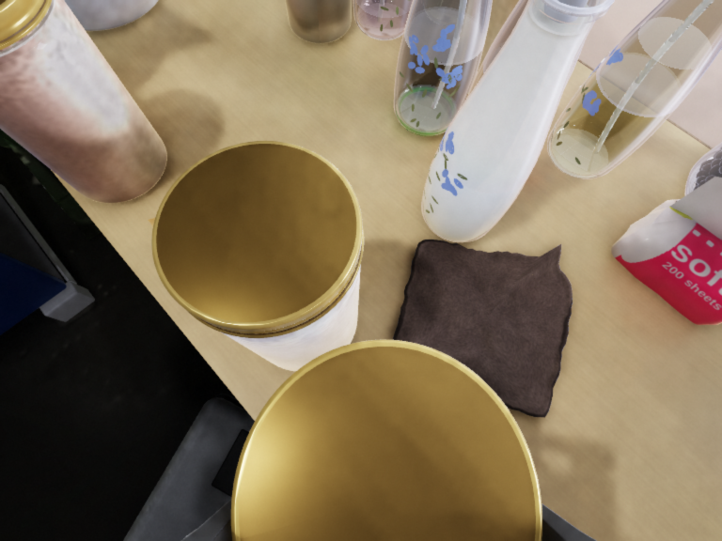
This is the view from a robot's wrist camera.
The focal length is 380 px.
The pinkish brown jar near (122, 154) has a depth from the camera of 0.313 m.
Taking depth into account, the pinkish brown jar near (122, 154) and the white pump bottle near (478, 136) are 0.278 m apart.
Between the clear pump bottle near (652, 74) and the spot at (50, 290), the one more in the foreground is the clear pump bottle near (652, 74).
